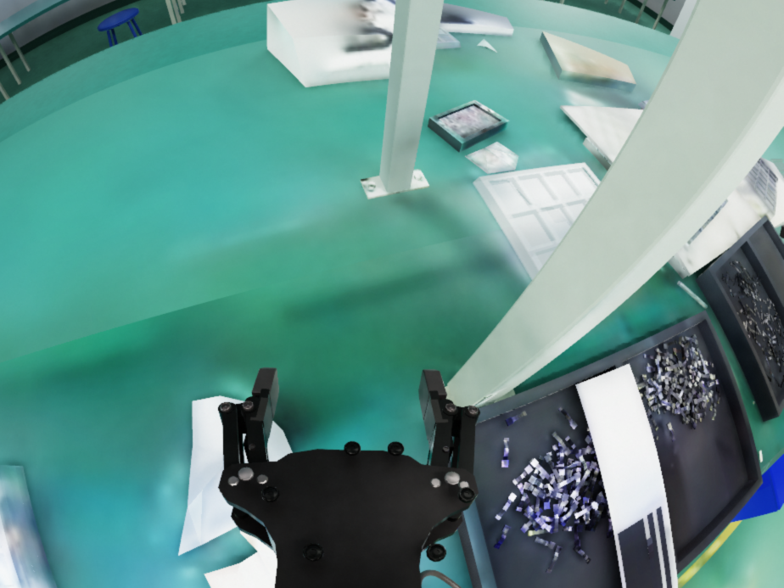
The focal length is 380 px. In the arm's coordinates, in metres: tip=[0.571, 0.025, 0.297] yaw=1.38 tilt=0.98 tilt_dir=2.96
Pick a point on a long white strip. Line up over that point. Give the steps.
Long white strip: at (610, 422)
Where the gripper would land: (349, 427)
Gap right in the picture ≈ 0.281 m
Gap up in the picture ≈ -0.017 m
Picture right, in the arm's axes = (cos(yaw), sin(yaw)) = (cos(1.38), sin(1.38)) = (0.190, 0.982)
Picture up, in the arm's axes = (-sin(yaw), cos(yaw)) = (-0.982, 0.190)
Move = gap right · picture right + gap up · picture up = 0.281 · (0.190, 0.982) + (-0.017) · (-0.982, 0.190) = (0.070, 0.273) m
Goal = tip + move = (0.571, 0.025) + (0.070, 0.273) = (0.641, 0.298) m
Distance to move = √(0.070² + 0.273²) = 0.282 m
Lined up to begin with (within 0.02 m)? 0.282 ≥ 0.02, so no
